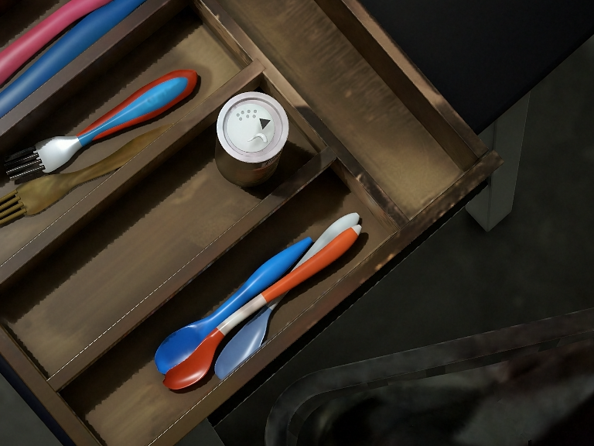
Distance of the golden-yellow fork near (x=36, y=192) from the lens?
I'd estimate 38.6 inches.
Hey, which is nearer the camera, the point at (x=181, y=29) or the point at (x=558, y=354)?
Closer: the point at (x=181, y=29)
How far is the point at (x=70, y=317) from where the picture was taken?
Maybe 38.3 inches.
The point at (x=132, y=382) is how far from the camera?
The camera is 38.2 inches from the point at (x=132, y=382).
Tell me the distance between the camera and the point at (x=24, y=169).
38.5 inches, roughly.
